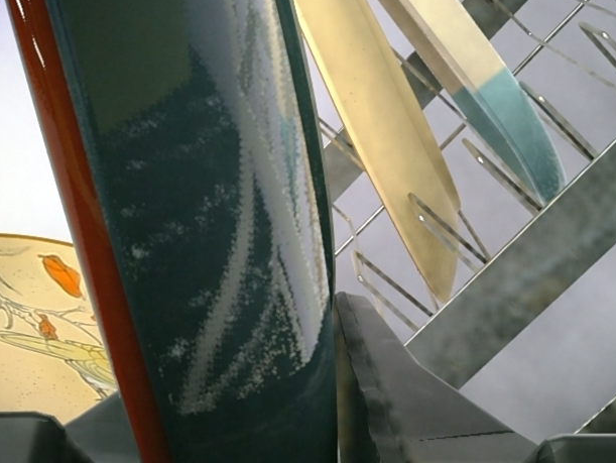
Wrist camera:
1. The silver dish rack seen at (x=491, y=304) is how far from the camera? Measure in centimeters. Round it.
33 cm
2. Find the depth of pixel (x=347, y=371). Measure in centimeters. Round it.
12 cm
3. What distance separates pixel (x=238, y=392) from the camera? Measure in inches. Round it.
3 in
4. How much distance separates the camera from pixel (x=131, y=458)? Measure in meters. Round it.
0.08 m
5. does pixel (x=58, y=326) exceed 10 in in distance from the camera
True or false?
True
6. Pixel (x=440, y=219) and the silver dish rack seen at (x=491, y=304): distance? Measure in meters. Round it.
0.04 m
